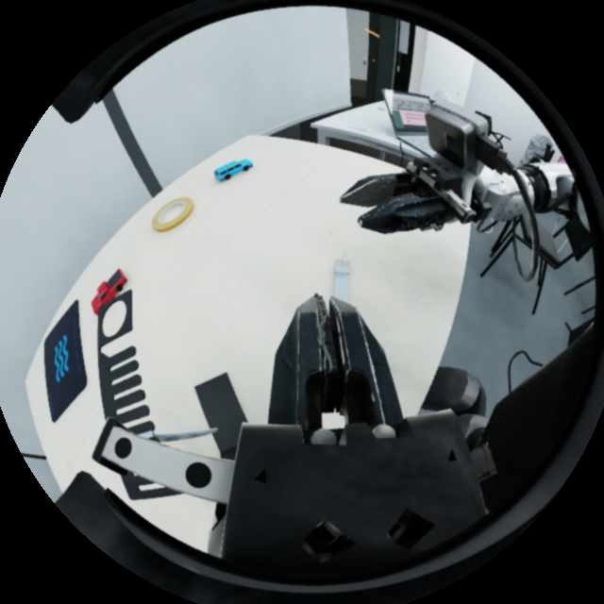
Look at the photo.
Question: Could you check if the blue toy car at (240, 166) is closer to the camera than 100 cm?
A. No
B. Yes
Answer: B

Question: How far back from the lens is the red toy car at (116, 285)?
A. 18.1 cm
B. 33.6 cm
C. 9.8 cm
D. 5.3 cm
Answer: B

Question: How far away does the surface at (315, 194) sit from the point where this was shot?
A. 27.0 cm
B. 16.8 cm
C. 43.3 cm
D. 10.5 cm
Answer: C

Question: Estimate how far the surface at (343, 185) lies from the surface at (293, 104) in the physical scene.
A. 90.1 cm
B. 47.7 cm
Answer: A

Question: Depth to the surface at (475, 464), please.
A. 4.2 cm
B. 2.4 cm
Answer: A

Question: is the yellow tape roll at (162, 210) further away than 20 cm from cam
A. Yes
B. No
Answer: A

